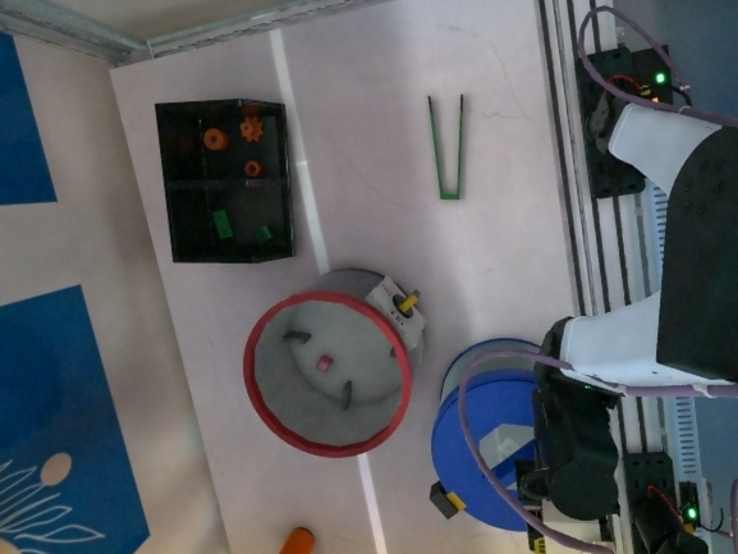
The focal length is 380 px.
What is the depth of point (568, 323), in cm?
37.2
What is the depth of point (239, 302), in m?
0.675
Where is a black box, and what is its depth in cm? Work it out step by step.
Pixel: (189, 207)
Edges: (219, 100), (231, 263)
Apparent size = √((231 − 219)² + (263 − 100)²) = 163 px
Real size ≈ 24.1 cm
Depth = focal length × real size / apparent size = 380 × 24.1 / 163 = 56.2 cm
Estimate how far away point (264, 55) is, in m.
0.608
